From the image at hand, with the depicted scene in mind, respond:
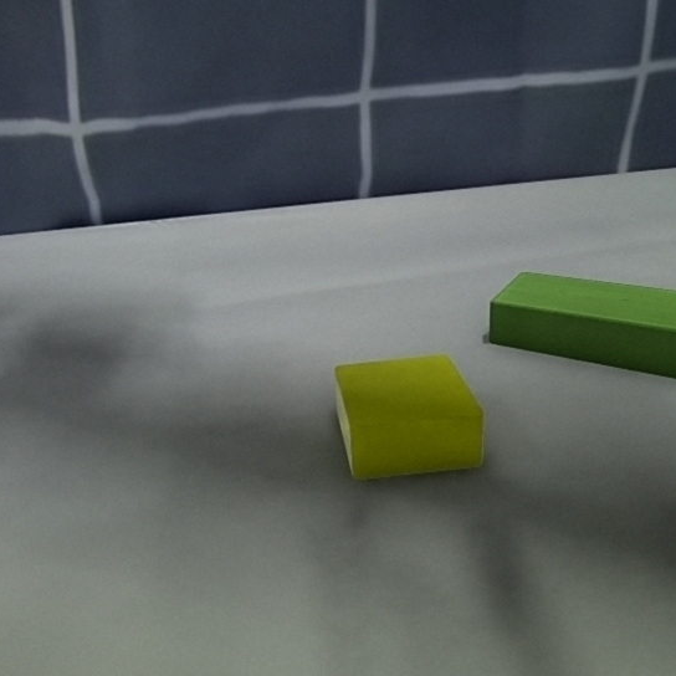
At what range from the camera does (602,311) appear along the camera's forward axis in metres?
0.19

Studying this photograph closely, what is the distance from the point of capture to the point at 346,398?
157 mm

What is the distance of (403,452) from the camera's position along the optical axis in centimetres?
14.9

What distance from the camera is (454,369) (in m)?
0.17

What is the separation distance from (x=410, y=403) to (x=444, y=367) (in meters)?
0.02

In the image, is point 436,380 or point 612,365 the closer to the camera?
point 436,380

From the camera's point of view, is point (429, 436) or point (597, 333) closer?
point (429, 436)

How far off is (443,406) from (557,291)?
79 millimetres

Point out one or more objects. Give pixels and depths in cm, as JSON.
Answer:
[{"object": "yellow square block", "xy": [424, 406], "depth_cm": 15.1}, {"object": "green block", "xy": [574, 307], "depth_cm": 19.7}]

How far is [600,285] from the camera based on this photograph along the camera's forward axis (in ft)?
0.69

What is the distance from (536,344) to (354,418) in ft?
0.26

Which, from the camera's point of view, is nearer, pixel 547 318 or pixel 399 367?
pixel 399 367

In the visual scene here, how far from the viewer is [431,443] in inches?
5.87

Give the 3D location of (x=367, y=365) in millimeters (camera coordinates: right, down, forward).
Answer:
(8, 7, 171)

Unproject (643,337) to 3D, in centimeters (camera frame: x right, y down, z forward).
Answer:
(8.2, 0.0, 18.5)

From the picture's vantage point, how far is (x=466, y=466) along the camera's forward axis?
153 mm

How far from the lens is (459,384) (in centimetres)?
16.0
